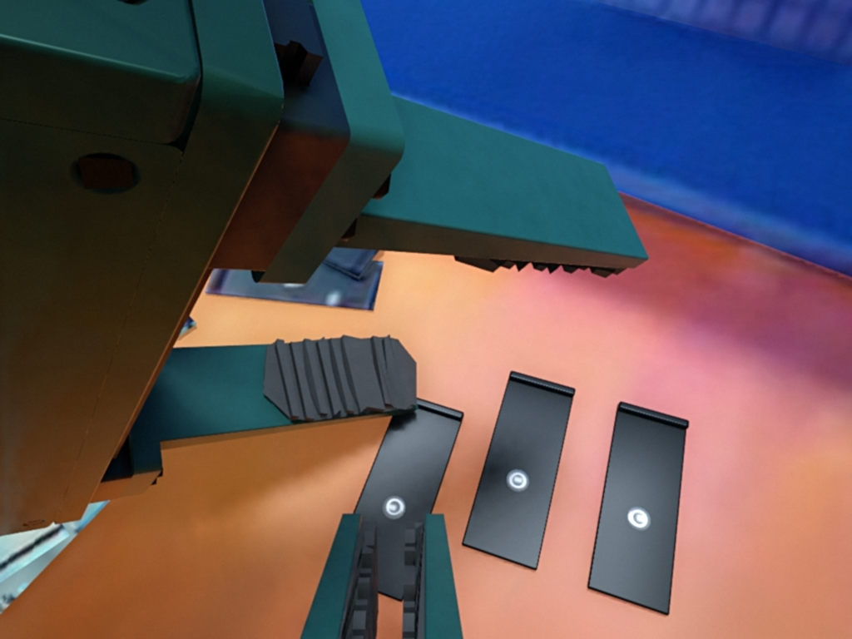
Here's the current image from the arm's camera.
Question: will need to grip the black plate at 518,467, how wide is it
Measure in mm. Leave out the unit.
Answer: 22

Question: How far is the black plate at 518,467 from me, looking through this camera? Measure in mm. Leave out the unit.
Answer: 177

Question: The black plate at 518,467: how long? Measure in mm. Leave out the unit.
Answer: 57

